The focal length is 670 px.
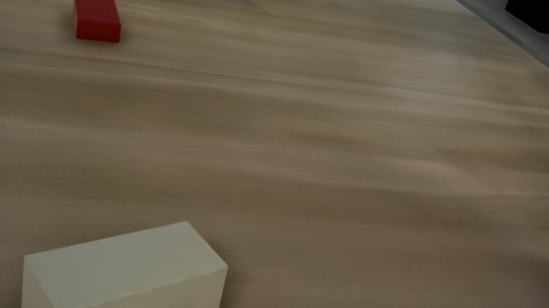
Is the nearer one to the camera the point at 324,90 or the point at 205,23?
the point at 324,90

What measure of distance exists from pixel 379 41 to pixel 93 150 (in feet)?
1.193

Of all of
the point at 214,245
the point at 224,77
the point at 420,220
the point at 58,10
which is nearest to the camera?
the point at 214,245

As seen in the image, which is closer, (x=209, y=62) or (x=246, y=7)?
(x=209, y=62)

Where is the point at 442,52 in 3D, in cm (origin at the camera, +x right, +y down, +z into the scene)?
(16.2, -9.8, 64.7)

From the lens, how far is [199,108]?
0.416 m

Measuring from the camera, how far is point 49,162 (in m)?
0.324

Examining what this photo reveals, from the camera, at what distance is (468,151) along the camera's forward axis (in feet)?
1.464

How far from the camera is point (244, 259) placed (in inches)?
11.37

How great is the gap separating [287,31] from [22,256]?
1.264 feet

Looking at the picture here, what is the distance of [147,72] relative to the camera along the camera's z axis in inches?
17.66

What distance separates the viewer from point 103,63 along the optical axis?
0.445 m

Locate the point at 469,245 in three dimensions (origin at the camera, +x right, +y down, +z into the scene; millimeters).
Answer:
(98, 47, 339)

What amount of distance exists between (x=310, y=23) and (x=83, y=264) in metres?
0.461

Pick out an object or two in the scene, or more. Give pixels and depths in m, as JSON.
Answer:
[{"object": "red rectangular block", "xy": [99, 14], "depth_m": 0.483}]

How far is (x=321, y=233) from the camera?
1.048 ft

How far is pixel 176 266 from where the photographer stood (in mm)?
226

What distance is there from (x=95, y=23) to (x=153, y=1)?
0.131 m
